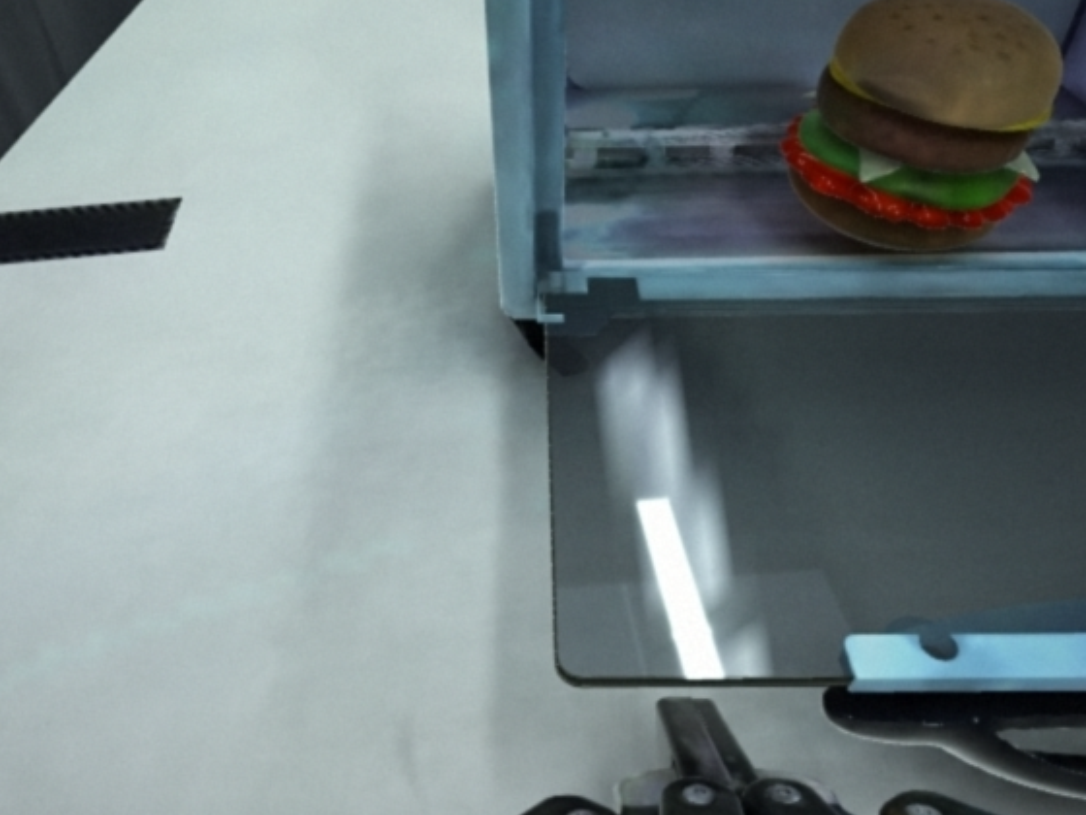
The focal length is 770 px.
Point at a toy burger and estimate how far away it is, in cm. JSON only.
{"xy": [896, 173], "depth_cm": 24.0}
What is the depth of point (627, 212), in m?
0.286
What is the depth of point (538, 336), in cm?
28.4
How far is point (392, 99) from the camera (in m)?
0.467
